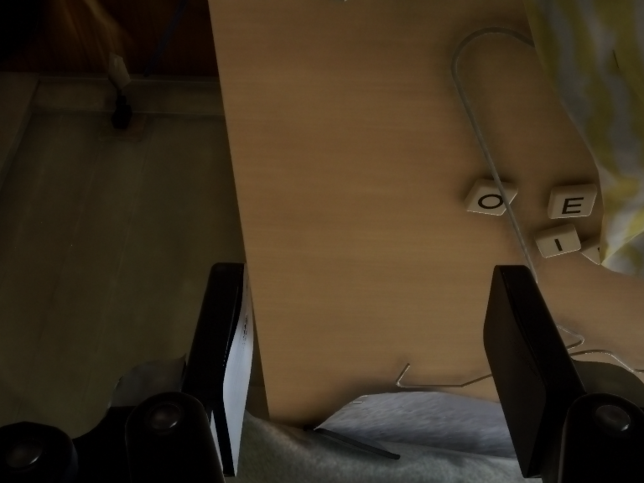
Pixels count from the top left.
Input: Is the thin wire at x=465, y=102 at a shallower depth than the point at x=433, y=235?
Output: Yep.
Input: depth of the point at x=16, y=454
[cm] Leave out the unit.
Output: 9
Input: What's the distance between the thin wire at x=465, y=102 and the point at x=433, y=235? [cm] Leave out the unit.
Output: 9
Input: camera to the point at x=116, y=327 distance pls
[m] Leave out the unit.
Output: 0.91
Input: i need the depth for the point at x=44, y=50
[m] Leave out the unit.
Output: 1.15
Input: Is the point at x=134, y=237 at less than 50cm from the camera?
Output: Nope.
